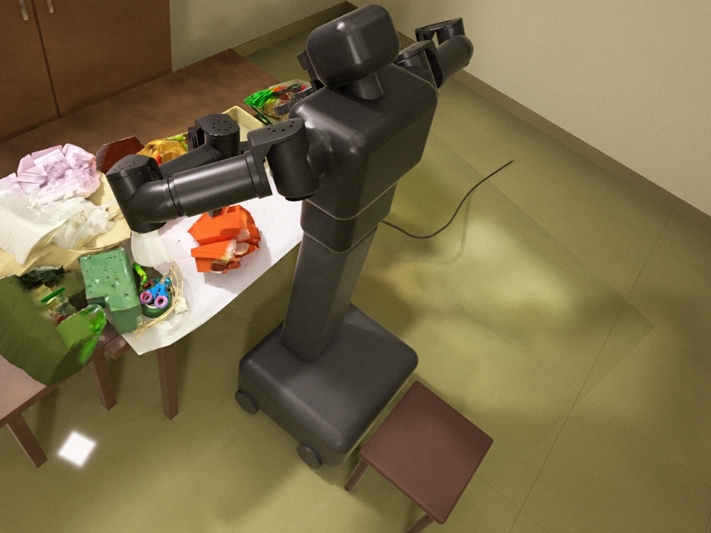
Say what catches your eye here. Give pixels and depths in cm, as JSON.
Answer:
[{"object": "white draped sheet", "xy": [69, 225], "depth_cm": 135.2}, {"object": "blue handled scissors", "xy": [160, 295], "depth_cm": 143.5}, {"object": "open weave cane basket", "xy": [155, 320], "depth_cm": 138.2}, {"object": "crumpled lilac cloth", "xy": [55, 177], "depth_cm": 140.6}, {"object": "stool", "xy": [443, 466], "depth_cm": 160.8}, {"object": "cream rounded container", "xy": [112, 239], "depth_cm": 141.5}]

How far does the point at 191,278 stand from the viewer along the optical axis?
1.532m

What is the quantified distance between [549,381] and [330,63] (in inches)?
67.57

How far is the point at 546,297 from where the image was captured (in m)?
2.578

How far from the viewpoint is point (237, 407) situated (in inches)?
75.86

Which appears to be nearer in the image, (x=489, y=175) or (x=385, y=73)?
(x=385, y=73)

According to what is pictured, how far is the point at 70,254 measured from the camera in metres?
1.375

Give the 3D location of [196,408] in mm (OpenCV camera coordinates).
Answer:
(-543, 486, 1892)

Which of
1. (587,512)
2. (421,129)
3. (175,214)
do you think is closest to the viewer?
(175,214)

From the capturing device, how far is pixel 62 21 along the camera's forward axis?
171.1 centimetres

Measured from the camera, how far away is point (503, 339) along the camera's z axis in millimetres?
2367

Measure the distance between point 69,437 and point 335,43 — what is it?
1.473 m

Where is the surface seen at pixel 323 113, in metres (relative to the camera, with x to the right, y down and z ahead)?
(-0.061, -0.297, 1.072)

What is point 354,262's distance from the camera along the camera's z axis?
1.482m

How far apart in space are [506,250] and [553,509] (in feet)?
3.979

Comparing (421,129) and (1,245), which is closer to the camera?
(421,129)

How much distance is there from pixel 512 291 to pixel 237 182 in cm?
182.4

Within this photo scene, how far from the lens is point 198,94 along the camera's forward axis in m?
2.040
